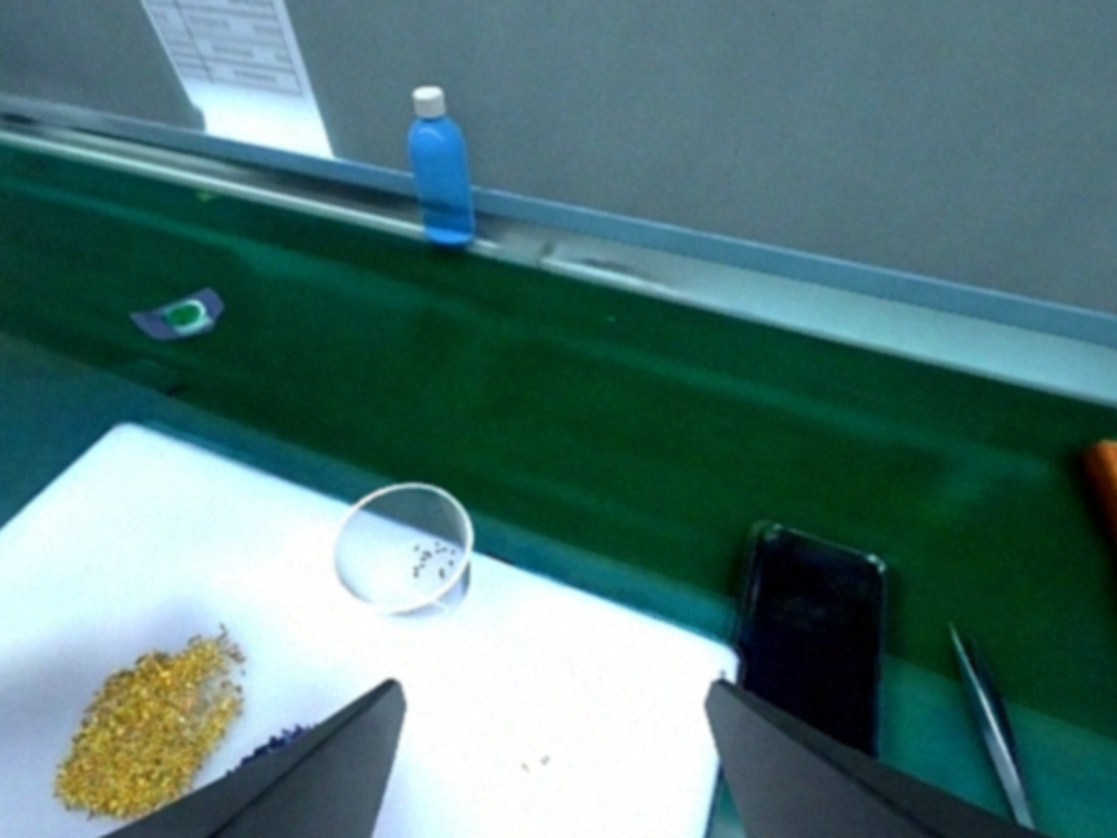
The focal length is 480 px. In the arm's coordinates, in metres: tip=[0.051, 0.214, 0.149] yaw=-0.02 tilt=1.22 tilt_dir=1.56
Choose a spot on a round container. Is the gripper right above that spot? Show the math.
Round container: pixel (369, 553)
Going straight down, the gripper lands at: (549, 752)
Offset right in the image: about -0.103 m
Offset up in the image: about 0.099 m
Image right, in the arm's axes = (cos(yaw), sin(yaw)) = (cos(-0.02), sin(-0.02)) = (1.000, -0.020)
Image up, in the arm's axes = (-sin(yaw), cos(yaw)) = (0.020, 1.000)
Move = offset right * image right + offset up * image up = -0.103 * (1.000, -0.020) + 0.099 * (0.020, 1.000) = (-0.101, 0.101) m
New position = tip + move = (0.051, 0.214) + (-0.101, 0.101) = (-0.050, 0.315) m
Length of the move = sqrt((-0.101)^2 + 0.101^2) = 0.143 m
Lined up (within 0.02 m)? 0.143 >= 0.02, so no
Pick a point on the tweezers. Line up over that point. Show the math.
Tweezers: pixel (982, 697)
Going straight down, the gripper lands at: (549, 752)
Offset right in the image: about 0.232 m
Offset up in the image: about 0.028 m
Image right, in the arm's axes = (cos(yaw), sin(yaw)) = (cos(-0.02), sin(-0.02)) = (1.000, -0.020)
Image up, in the arm's axes = (-sin(yaw), cos(yaw)) = (0.020, 1.000)
Move = offset right * image right + offset up * image up = 0.232 * (1.000, -0.020) + 0.028 * (0.020, 1.000) = (0.233, 0.023) m
New position = tip + move = (0.051, 0.214) + (0.233, 0.023) = (0.284, 0.237) m
Length of the move = sqrt(0.233^2 + 0.023^2) = 0.234 m
Lined up before the move (within 0.02 m)? 0.234 >= 0.02, so no
